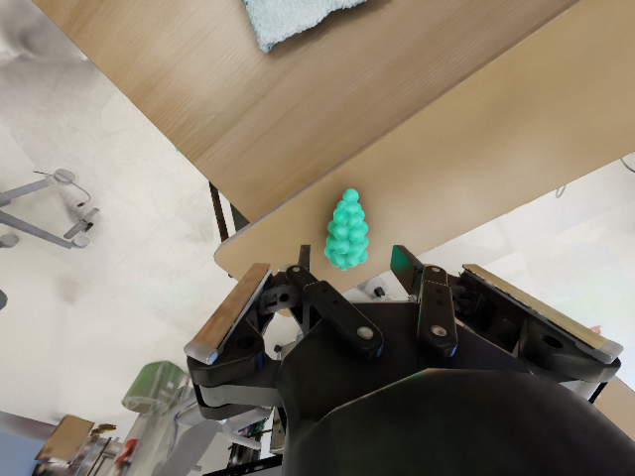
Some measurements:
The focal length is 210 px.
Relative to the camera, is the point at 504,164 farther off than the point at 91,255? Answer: No.
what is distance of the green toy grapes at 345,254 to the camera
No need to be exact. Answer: It's roughly 8 inches from the lens.
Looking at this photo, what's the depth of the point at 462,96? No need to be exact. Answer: Estimated at 7 inches.
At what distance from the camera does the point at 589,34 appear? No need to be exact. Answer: Looks like 6 inches.
